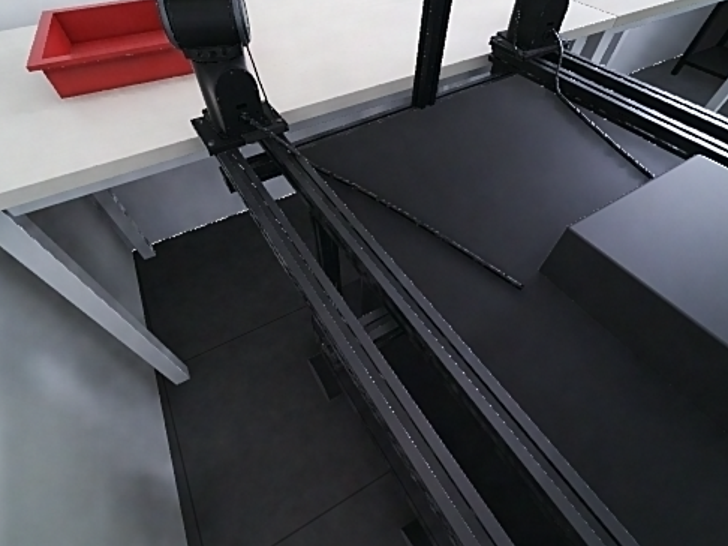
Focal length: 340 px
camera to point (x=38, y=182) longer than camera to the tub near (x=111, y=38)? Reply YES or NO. NO.
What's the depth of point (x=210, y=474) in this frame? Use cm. 90.8
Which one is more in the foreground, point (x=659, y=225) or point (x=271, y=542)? point (x=659, y=225)
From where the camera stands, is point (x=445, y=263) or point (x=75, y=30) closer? point (x=445, y=263)
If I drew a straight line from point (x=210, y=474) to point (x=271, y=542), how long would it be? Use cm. 24.1
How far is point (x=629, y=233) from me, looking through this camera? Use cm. 34.3
